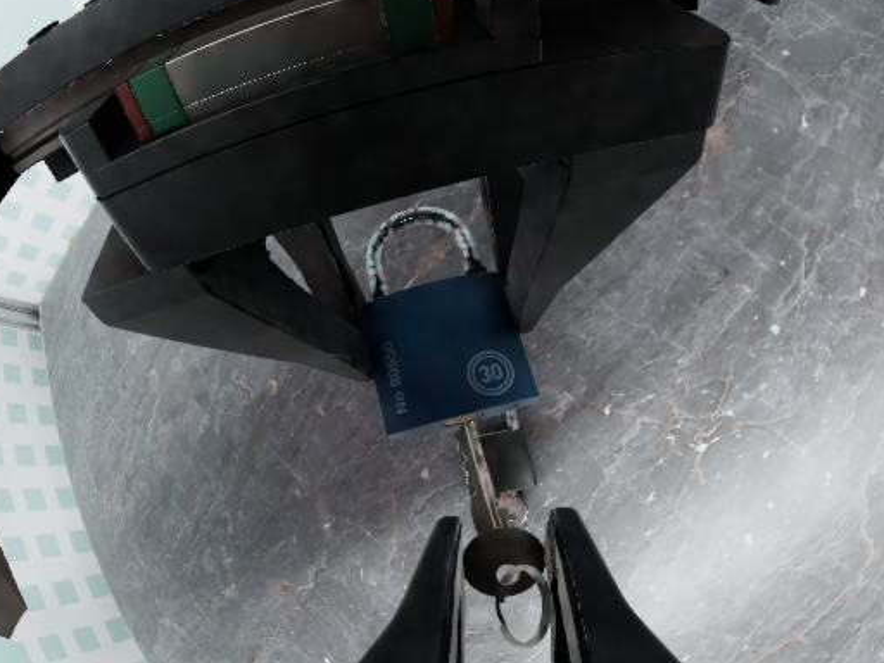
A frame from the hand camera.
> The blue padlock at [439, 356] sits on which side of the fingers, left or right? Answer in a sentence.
With the gripper as reference, the blue padlock at [439, 356] sits to the left.
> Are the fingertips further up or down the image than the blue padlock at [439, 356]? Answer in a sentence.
In the image, the fingertips appear further down.
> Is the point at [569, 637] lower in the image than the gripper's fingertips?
Yes.
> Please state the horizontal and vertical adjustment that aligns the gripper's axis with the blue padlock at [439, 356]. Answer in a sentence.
The gripper should go 0.013 m to the left and 0.030 m up.
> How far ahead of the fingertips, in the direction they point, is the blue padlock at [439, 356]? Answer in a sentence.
Measured along the approach axis, the fingertips are short of the blue padlock at [439, 356] by 0.028 m.
